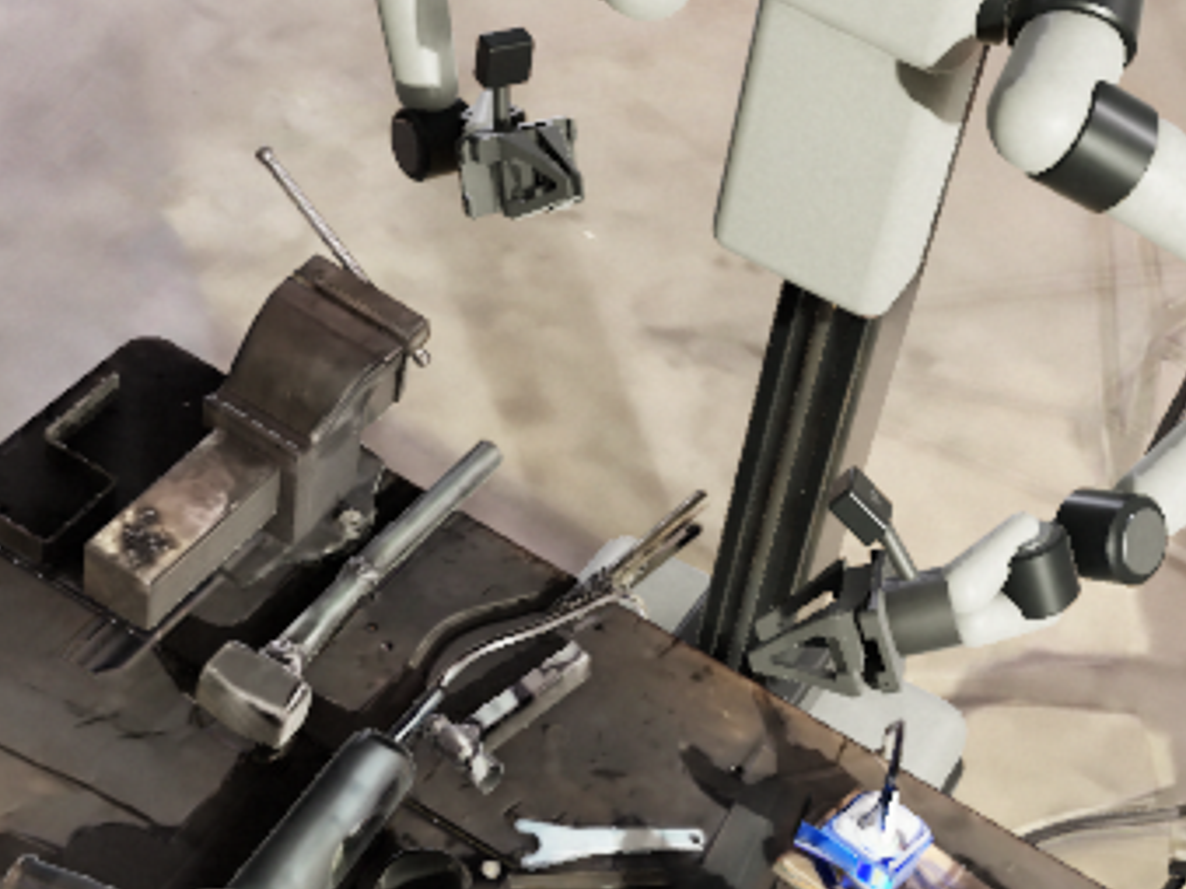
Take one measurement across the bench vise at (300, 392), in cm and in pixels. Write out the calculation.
True span ≈ 21.3 cm
Edges: (271, 569), (317, 294)
Apparent span = √((317 − 271)² + (569 − 294)²) = 279 px
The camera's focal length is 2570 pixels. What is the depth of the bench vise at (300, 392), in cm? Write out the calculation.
Depth = focal length × true span ÷ apparent span = 2570 × 21.3 ÷ 279 = 196.2 cm
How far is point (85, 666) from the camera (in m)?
1.891
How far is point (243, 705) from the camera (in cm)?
185.0
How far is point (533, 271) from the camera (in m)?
3.486
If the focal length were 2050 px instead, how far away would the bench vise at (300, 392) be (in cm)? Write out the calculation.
Depth = focal length × true span ÷ apparent span = 2050 × 21.3 ÷ 279 = 156.5 cm
